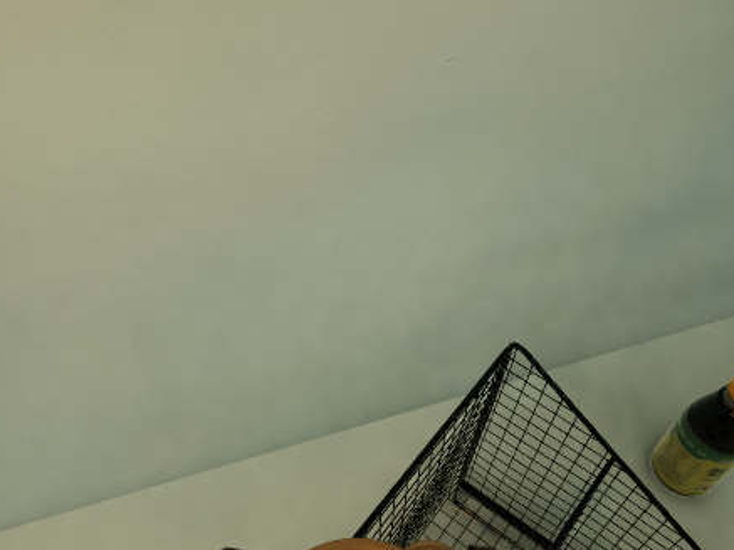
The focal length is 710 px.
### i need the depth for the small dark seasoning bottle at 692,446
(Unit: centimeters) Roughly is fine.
Approximately 62 cm.

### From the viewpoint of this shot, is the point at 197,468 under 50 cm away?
No.

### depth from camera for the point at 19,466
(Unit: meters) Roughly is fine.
Close to 0.53 m.

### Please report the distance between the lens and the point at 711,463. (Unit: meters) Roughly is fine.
Its depth is about 0.62 m.

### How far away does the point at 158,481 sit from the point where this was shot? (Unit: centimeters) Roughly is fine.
It's roughly 63 cm from the lens.

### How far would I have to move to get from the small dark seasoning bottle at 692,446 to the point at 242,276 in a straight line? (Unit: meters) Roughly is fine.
Somewhere around 0.41 m.

